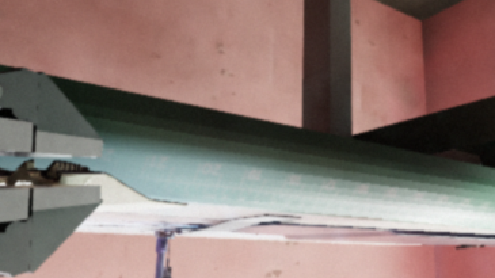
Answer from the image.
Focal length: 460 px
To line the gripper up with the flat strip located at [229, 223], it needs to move 2 cm right.
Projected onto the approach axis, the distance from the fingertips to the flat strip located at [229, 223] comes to 16 cm.
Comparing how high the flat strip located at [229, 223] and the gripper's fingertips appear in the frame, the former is lower.
